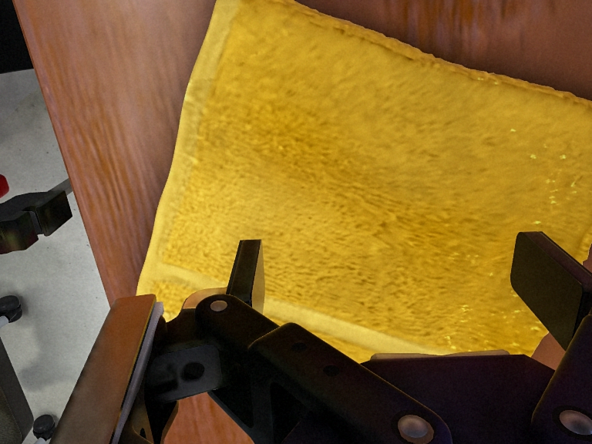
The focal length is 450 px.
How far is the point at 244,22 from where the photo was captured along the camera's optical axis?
0.153 m

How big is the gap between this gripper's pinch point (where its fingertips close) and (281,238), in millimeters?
44

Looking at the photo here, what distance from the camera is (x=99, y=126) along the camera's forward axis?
0.638 feet

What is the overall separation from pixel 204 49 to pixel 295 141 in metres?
0.044

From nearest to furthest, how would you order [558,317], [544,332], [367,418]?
[367,418] → [558,317] → [544,332]

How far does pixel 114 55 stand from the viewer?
18.3cm

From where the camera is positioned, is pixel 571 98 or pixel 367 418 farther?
pixel 571 98

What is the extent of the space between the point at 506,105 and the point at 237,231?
0.115 m

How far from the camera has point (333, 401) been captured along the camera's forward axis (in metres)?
0.077

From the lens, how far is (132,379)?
0.283 feet

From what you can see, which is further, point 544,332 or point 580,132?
point 544,332

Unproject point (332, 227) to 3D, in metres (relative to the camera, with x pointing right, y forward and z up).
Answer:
(0.016, 0.193, -0.002)

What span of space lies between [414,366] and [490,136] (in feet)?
0.370

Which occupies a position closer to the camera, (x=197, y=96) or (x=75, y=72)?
(x=197, y=96)

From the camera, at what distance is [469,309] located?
207 millimetres

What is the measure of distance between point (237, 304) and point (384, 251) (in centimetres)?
10.2

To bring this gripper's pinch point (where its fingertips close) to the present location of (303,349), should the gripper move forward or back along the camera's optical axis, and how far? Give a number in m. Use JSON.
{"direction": "back", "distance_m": 0.081}

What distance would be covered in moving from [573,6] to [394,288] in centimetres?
13.3

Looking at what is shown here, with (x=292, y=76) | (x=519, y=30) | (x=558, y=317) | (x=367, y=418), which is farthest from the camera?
(x=519, y=30)

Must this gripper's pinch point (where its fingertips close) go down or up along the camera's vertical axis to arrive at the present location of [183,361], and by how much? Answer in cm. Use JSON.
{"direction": "down", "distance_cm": 2.6}

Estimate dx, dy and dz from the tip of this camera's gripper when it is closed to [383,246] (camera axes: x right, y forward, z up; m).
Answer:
(0.007, 0.027, -0.003)

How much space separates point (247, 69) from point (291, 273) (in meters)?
0.088

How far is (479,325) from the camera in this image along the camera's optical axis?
210 mm

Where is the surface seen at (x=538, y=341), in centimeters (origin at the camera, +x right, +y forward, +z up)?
(11.0, 20.7, -5.4)

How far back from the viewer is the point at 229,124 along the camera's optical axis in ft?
0.531

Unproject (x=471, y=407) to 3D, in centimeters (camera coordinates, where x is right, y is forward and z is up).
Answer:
(3.2, 8.2, -3.3)

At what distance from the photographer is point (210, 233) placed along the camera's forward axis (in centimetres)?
19.0
